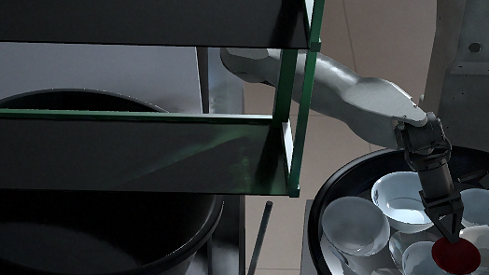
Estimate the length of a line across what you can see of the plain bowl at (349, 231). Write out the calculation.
Physical size ≈ 13.4 cm
Opposite edges: (322, 226), (389, 226)
Apparent size = 389 - 322 = 67 px
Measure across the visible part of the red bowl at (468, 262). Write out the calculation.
Physical size ≈ 9.2 cm
Opposite edges: (432, 256), (480, 256)
Apparent size = 480 - 432 = 48 px
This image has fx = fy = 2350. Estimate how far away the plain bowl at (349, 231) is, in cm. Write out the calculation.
Depth = focal length × physical size / apparent size = 2350 × 13.4 / 67 = 470.0 cm
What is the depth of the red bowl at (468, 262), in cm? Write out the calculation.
Depth = focal length × physical size / apparent size = 2350 × 9.2 / 48 = 450.4 cm
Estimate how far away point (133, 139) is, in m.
4.15
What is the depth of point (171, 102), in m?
4.89
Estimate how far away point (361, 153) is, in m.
6.07
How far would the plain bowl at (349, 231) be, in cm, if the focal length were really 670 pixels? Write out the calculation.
Depth = focal length × physical size / apparent size = 670 × 13.4 / 67 = 134.0 cm
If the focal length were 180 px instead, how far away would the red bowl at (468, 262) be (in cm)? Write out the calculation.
Depth = focal length × physical size / apparent size = 180 × 9.2 / 48 = 34.5 cm
